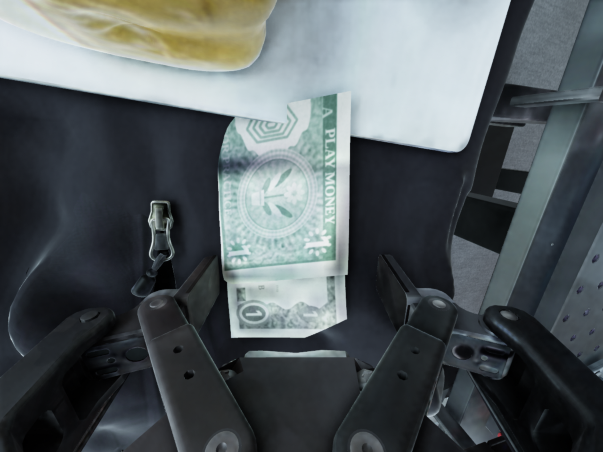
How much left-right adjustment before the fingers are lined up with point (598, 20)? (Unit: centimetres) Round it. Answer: 16 centimetres to the right
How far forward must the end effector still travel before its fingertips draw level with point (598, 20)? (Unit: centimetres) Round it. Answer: 3 centimetres
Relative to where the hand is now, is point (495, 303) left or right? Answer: Right
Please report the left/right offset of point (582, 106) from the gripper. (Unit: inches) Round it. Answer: 6 inches to the right
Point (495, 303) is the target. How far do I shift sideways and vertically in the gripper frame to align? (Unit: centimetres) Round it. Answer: 15 centimetres to the right, 5 centimetres down
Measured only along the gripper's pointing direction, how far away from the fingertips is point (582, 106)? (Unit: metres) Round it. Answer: 0.02 metres
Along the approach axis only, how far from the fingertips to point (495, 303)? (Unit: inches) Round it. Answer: 1 inch
